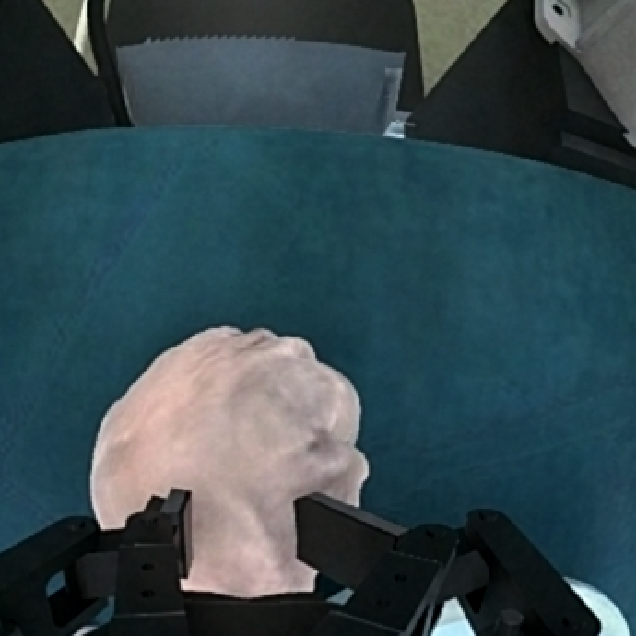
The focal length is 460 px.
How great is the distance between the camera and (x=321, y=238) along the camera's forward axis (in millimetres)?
217

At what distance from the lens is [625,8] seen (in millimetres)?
160

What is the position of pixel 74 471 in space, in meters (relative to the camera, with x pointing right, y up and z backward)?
(-0.125, -0.078, -0.202)

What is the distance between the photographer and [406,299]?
0.224 metres

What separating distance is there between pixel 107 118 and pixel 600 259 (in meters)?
0.509

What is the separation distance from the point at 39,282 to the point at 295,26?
795 mm

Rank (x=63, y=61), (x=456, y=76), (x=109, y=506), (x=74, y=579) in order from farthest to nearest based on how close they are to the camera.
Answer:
(x=456, y=76) → (x=63, y=61) → (x=109, y=506) → (x=74, y=579)

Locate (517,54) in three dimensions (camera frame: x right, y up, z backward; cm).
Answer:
(14.9, 19.4, -27.6)

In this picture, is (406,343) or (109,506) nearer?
(109,506)

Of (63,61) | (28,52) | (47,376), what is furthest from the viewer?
(63,61)

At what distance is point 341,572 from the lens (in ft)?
0.371

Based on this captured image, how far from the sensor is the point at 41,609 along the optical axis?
0.230 feet

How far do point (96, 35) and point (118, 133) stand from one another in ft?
0.636

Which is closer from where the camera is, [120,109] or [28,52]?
[28,52]

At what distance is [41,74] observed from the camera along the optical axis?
0.945 feet

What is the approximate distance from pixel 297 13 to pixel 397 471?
869 mm

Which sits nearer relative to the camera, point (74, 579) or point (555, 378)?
point (74, 579)

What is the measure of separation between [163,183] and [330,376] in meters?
0.126

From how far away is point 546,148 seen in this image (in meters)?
0.255

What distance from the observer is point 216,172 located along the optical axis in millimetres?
210

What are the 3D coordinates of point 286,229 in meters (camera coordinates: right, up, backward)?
(-0.014, 0.042, -0.215)

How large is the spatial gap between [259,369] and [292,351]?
22mm

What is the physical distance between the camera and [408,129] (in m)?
0.530
